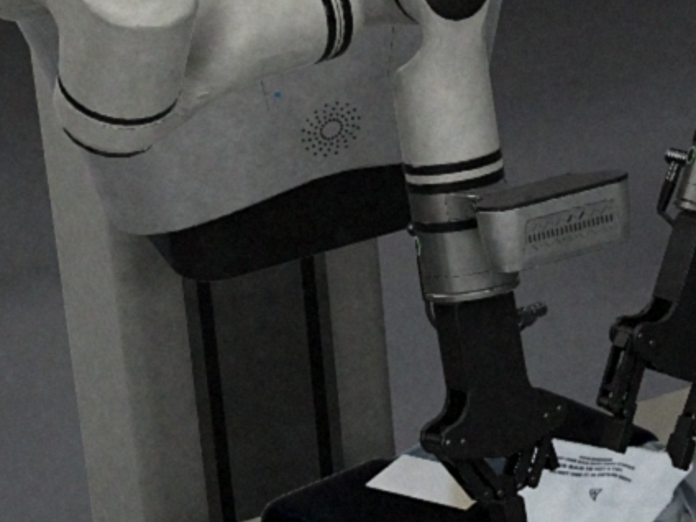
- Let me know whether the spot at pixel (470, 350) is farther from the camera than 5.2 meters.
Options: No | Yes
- No
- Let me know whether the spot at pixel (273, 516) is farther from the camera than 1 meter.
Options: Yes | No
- Yes
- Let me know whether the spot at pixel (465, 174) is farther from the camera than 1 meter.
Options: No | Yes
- Yes
